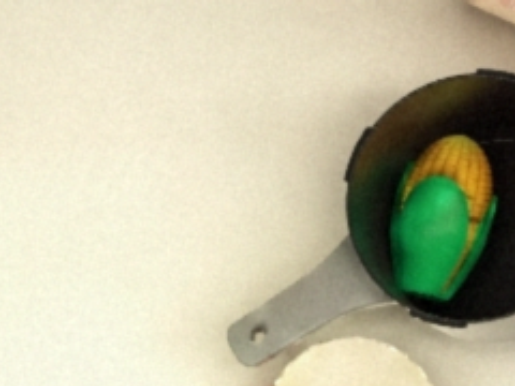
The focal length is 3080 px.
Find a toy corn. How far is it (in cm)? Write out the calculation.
Pixel: (434, 202)
Endpoints: (414, 295), (467, 137)
Span in pixels = √((467 - 414)² + (295 - 137)²) = 167 px
Real span ≈ 7.8 cm
Distance = focal length × real span / span in pixels = 3080 × 7.8 / 167 = 143.9 cm
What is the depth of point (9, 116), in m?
1.496
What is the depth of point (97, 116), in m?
1.493
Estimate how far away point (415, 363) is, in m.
1.410
